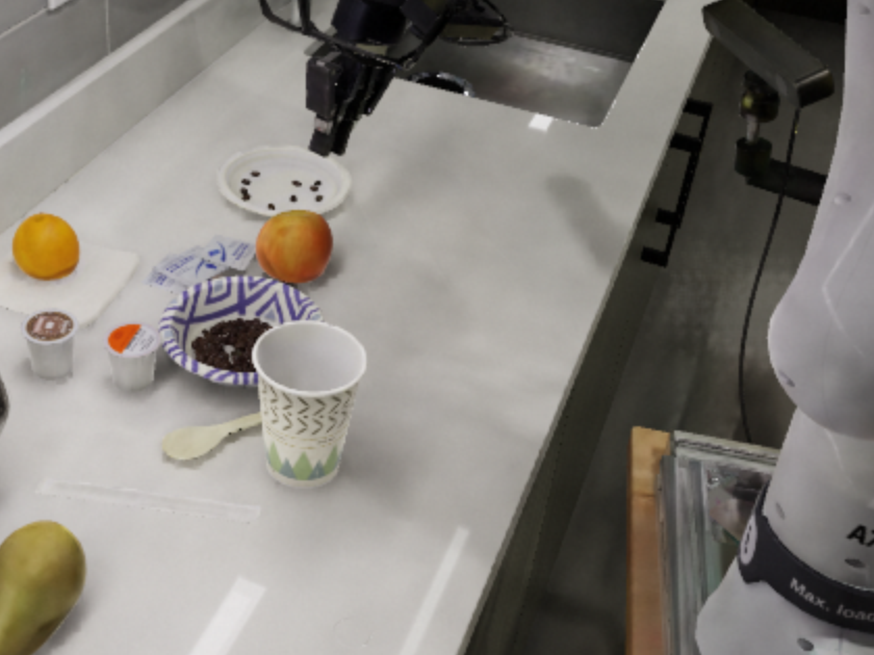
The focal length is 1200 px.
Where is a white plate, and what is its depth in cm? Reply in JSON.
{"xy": [333, 175], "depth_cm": 136.0}
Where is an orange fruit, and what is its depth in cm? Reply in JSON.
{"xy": [48, 254], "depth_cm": 115.5}
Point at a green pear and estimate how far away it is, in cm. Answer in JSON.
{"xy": [9, 633], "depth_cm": 80.2}
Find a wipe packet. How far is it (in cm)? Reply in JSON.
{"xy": [188, 275], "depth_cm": 118.8}
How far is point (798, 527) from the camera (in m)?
0.79
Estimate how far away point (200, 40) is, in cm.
155.1
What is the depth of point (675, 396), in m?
2.38
